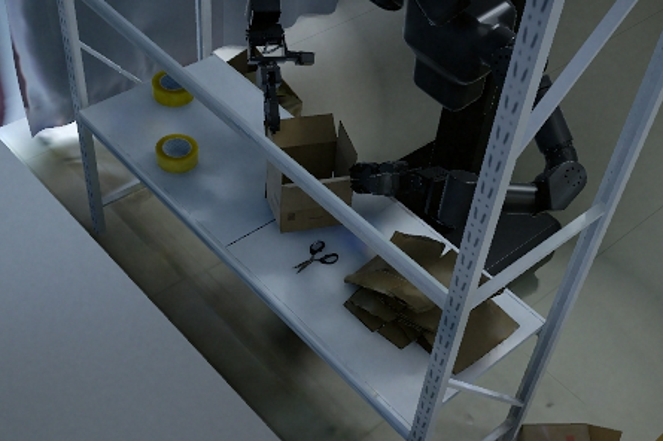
[INFO] the yellow tape roll near (173,145) - width (m): 0.12
